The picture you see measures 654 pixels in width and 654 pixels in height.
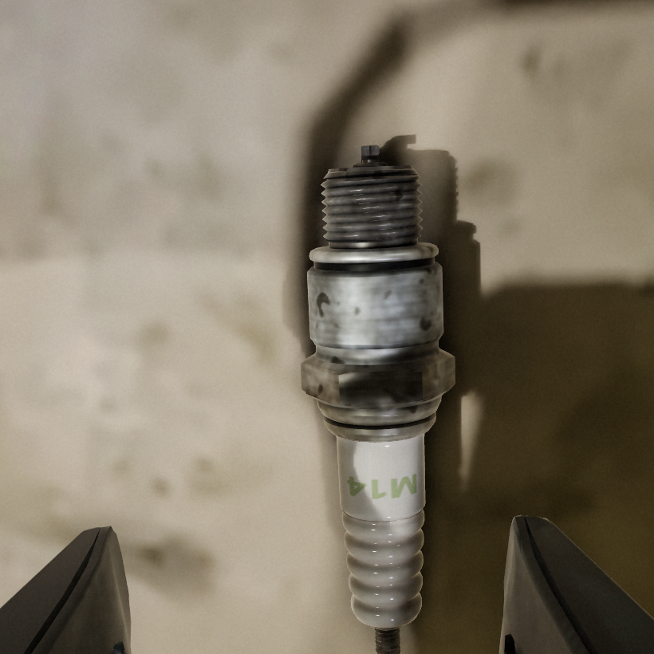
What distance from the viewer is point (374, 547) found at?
0.135 m

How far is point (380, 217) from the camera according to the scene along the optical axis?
0.126 metres

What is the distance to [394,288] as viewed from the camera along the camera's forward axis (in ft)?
0.411

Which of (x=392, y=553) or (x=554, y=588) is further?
(x=392, y=553)

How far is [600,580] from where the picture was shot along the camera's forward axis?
0.270 feet

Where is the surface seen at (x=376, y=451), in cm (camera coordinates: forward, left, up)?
(13.2, -0.7, -1.8)

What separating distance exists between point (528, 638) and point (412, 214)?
0.064 m

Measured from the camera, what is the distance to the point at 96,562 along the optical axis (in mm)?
88

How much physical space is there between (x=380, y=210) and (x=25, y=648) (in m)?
0.076

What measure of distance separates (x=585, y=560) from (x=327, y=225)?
63 millimetres

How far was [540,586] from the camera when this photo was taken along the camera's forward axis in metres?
0.081

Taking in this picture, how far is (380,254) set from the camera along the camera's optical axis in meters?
0.125

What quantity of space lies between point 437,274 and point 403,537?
0.131 feet

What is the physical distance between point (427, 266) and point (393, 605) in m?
0.052

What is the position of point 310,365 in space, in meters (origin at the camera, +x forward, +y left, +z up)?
(0.134, 0.002, -0.006)

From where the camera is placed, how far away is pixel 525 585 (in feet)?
0.282

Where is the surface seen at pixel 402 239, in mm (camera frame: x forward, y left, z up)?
(128, -11, 12)

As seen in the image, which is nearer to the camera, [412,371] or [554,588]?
[554,588]

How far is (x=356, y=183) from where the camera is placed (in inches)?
4.97
